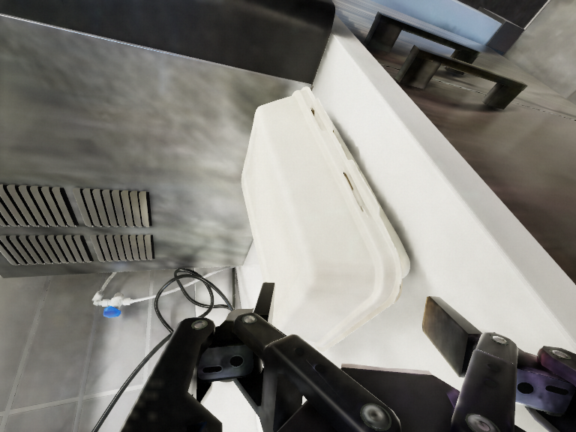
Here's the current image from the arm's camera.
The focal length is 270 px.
Question: Are the camera and the spot at pixel (34, 80) separated by more than 11 cm? (Y/N)
Answer: Y.

Question: Are the camera and the spot at pixel (517, 373) separated by more than 20 cm? (Y/N)
Answer: N.

Question: Are the camera and the spot at pixel (573, 152) separated by more than 79 cm? (Y/N)
Answer: N.

Question: Are the camera and the beige takeout container seen at (311, 250) separated by more than 10 cm? (Y/N)
Answer: Y.

Question: Are the camera and the spot at pixel (326, 431) separated by more than 3 cm? (Y/N)
Answer: Y.

Question: Are the camera and the spot at pixel (551, 309) separated by more than 30 cm? (Y/N)
Answer: N.

